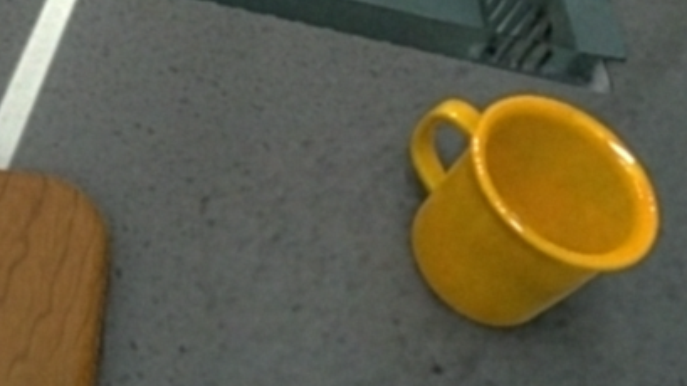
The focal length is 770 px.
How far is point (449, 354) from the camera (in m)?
0.321
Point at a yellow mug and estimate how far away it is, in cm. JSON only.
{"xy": [516, 185], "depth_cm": 36.0}
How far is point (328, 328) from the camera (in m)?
0.314
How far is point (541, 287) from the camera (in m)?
0.301
